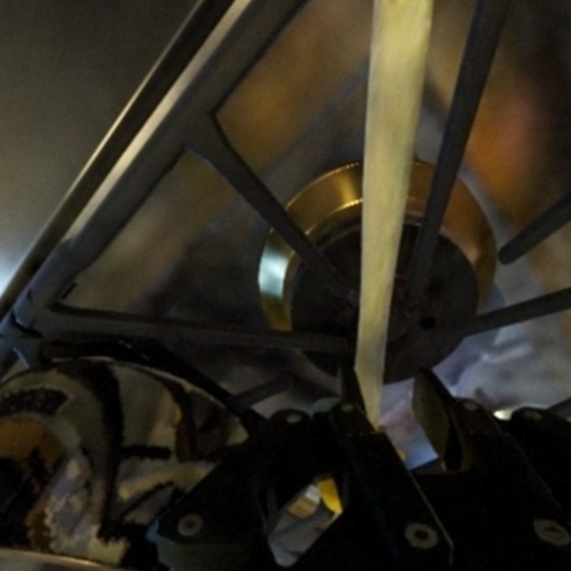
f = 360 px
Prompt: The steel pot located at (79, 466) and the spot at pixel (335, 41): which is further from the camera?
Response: the spot at pixel (335, 41)

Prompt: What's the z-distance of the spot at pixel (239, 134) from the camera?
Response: 19 cm

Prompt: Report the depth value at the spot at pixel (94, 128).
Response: 16 cm

